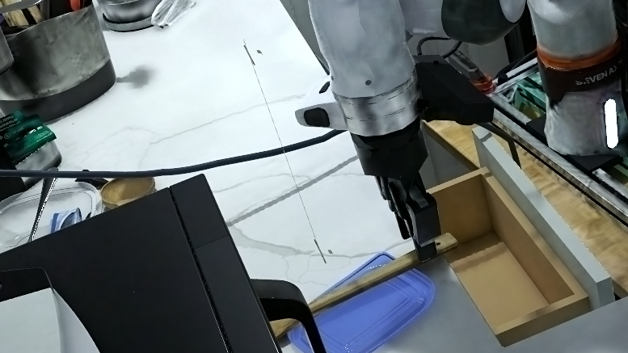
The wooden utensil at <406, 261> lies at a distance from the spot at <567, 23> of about 0.4 m.
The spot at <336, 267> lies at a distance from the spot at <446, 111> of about 0.3 m.
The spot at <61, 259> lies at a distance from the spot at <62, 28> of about 1.0 m.
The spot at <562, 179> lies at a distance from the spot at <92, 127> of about 0.7 m.
